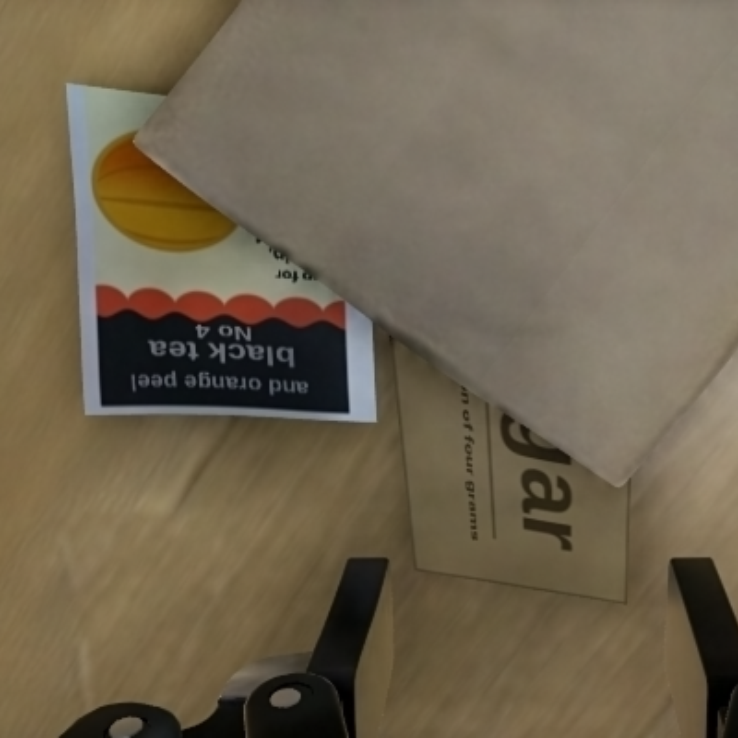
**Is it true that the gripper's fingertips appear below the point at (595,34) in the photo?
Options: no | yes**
yes

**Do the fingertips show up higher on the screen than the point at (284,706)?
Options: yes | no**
yes

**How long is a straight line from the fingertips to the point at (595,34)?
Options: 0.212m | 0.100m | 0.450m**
0.100m

